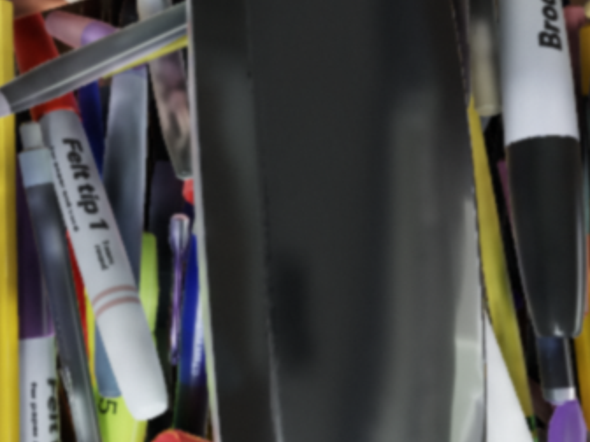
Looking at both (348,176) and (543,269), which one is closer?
(348,176)

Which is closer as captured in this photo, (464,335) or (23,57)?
(464,335)

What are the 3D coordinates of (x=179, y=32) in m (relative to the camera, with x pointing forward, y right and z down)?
(0.193, -0.029, -0.048)

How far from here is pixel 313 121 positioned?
0.165m

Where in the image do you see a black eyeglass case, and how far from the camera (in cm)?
(315, 218), 16.4 cm

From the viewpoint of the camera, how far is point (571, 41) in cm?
21.6

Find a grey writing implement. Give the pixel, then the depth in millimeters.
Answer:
[34, 172], 196 millimeters

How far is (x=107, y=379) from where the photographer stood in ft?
0.605

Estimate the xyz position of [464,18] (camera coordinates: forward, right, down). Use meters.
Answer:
(0.209, 0.046, -0.056)

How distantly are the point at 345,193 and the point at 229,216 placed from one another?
0.084 ft

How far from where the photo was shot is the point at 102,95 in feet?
0.730

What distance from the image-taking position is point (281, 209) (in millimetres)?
162

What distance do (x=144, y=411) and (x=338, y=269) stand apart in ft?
0.168

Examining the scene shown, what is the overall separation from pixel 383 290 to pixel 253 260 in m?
0.030

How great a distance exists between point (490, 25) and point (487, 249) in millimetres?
63

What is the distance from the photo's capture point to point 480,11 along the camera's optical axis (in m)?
0.215

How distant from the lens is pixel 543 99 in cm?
20.2

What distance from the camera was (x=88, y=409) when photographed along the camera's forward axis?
0.642ft

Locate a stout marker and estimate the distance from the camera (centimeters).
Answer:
(534, 78), 20.4 centimeters

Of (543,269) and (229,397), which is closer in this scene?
(229,397)
